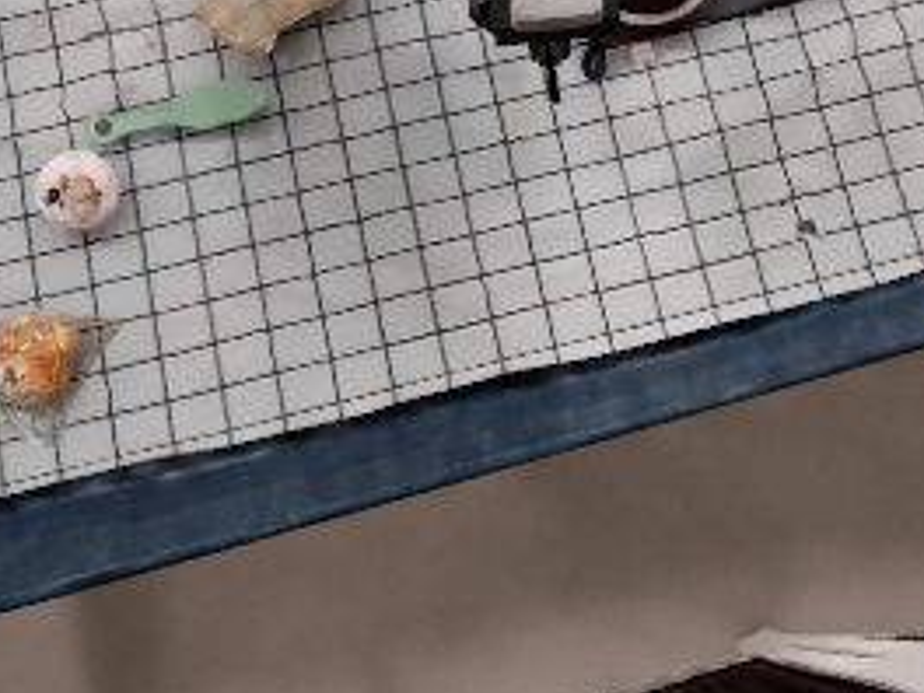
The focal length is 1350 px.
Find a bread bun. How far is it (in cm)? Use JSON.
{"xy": [64, 348], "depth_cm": 113.1}
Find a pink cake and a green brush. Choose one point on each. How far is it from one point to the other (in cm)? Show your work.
Pink cake: at (64, 180), depth: about 115.6 cm
Green brush: at (215, 106), depth: about 120.7 cm
Gap across the image: about 13.3 cm
Depth gap = 120.7 - 115.6 = 5.1 cm
Total distance = sqrt(gap across the image^2 + depth gap^2) = sqrt(13.3^2 + 5.1^2) = 14.2 cm
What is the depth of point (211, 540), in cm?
113.2
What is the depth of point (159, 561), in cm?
113.0
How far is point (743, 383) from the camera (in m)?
1.17
